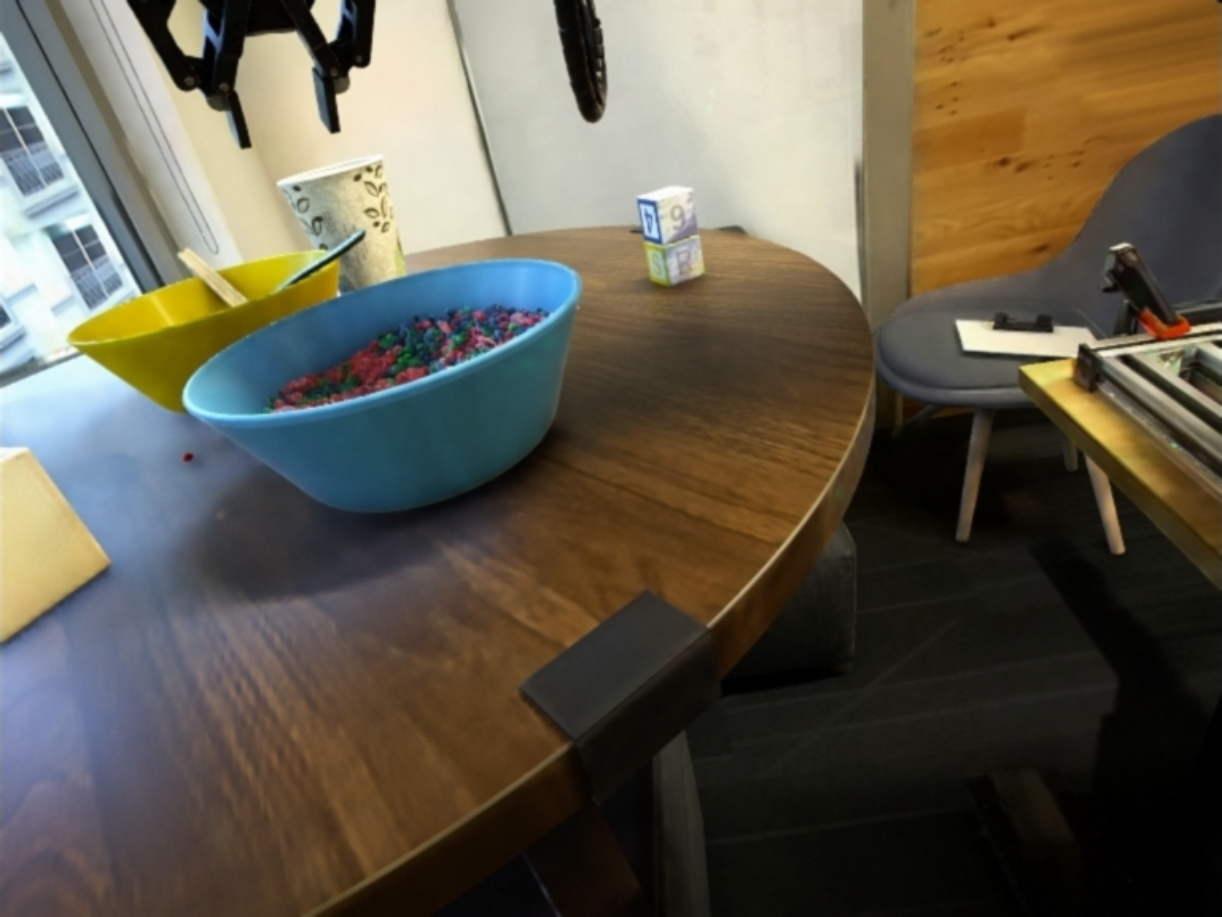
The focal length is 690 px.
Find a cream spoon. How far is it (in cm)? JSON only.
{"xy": [214, 282], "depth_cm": 53.4}
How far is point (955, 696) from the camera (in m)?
1.35
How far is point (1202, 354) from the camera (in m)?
0.62
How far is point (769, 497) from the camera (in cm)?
25.3
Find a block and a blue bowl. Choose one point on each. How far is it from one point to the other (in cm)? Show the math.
Block: at (684, 266), depth ≈ 48.7 cm
Blue bowl: at (357, 438), depth ≈ 24.7 cm
Difference in the image plane ≈ 19.1 cm
Depth difference = 48.7 − 24.7 = 24.0 cm
Total distance = √(difference in the image plane² + depth difference²) = √(19.1² + 24.0²) = 30.7 cm
